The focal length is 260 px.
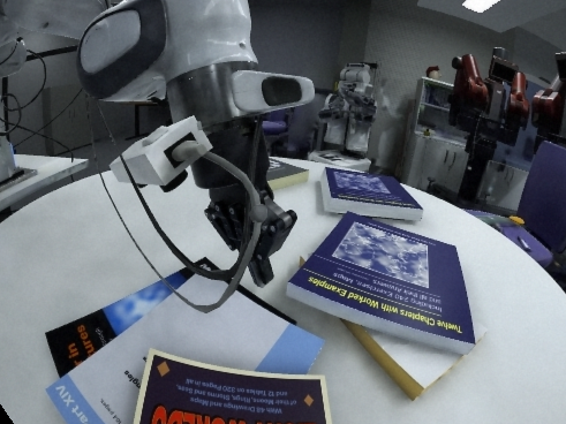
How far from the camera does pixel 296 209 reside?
1.743 ft

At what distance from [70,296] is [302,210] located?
441 millimetres

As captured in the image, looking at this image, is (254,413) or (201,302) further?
(201,302)

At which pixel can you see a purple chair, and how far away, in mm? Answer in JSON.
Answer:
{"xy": [559, 207], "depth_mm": 693}

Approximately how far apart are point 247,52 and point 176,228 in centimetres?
32.5

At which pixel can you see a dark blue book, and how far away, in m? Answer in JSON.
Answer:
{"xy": [405, 286], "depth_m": 0.261}

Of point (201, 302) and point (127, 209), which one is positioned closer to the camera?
point (201, 302)

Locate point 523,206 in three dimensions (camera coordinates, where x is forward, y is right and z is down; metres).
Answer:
(0.945, 1.281, -0.011)

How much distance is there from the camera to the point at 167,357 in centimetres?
14.7

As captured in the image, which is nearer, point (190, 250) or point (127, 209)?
point (190, 250)

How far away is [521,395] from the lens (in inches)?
5.29

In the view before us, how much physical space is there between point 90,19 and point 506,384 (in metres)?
0.677

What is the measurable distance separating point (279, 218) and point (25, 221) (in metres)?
0.575

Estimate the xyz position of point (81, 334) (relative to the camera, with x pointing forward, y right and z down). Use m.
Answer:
(0.183, -0.205, 0.123)

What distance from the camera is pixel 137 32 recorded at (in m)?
0.145

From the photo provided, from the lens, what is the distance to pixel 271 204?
22.4 cm

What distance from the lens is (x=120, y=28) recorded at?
141 mm

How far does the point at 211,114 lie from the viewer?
7.16 inches

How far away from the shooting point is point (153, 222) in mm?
118
